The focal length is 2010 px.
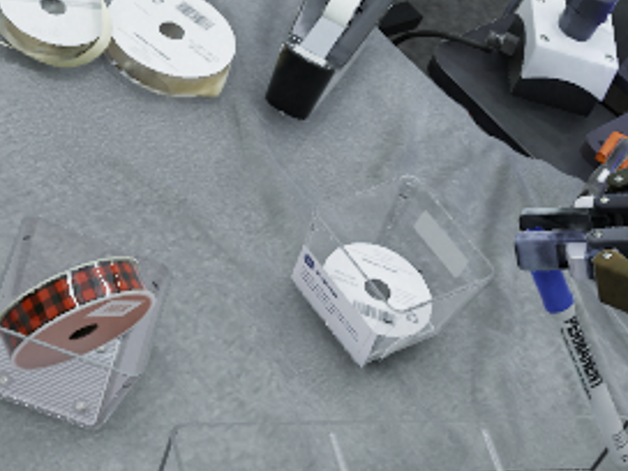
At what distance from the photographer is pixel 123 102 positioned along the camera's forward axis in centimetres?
146.4

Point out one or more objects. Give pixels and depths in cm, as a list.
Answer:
- black tape dispenser (294, 88): 149.2 cm

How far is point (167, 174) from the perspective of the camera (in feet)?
4.696

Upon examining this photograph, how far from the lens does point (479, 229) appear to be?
151.0 cm

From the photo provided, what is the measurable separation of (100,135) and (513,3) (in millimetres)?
502

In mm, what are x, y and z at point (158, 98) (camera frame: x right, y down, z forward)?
(-115, -101, 1481)

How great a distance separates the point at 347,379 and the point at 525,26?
408 mm

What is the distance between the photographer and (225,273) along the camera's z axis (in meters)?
1.389

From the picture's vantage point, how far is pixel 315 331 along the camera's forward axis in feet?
4.531

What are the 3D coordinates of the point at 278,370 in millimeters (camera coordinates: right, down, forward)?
(-24, 90, 1340)

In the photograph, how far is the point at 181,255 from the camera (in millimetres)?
1386

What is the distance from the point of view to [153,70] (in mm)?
1471

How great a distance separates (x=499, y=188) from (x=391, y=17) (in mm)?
1279

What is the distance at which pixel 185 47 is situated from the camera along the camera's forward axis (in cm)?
149.6
